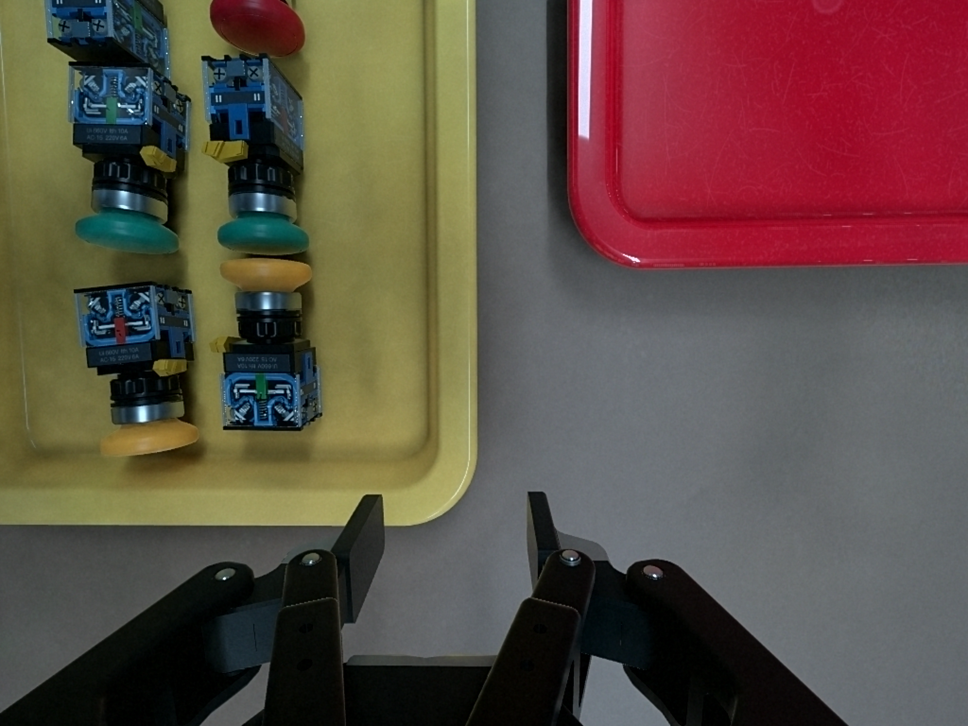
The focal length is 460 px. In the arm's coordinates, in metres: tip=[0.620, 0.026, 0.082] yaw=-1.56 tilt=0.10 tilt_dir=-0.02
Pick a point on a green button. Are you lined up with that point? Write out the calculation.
Green button: pixel (144, 134)
Going straight down, the gripper lands at: (464, 472)
Error right in the picture: about -0.138 m
Error up in the picture: about 0.153 m
Picture right, in the arm's axes = (cos(yaw), sin(yaw)) = (cos(-1.56), sin(-1.56)) = (0.011, -1.000)
Picture up, in the arm's axes = (-sin(yaw), cos(yaw)) = (1.000, 0.011)
Move = error right * picture right + error up * picture up = -0.138 * (0.011, -1.000) + 0.153 * (1.000, 0.011) = (0.151, 0.140) m
New position = tip + move = (0.620, 0.026) + (0.151, 0.140) = (0.771, 0.166) m
Distance to move = sqrt(0.151^2 + 0.140^2) = 0.206 m
Lined up (within 0.02 m)? 0.206 >= 0.02, so no
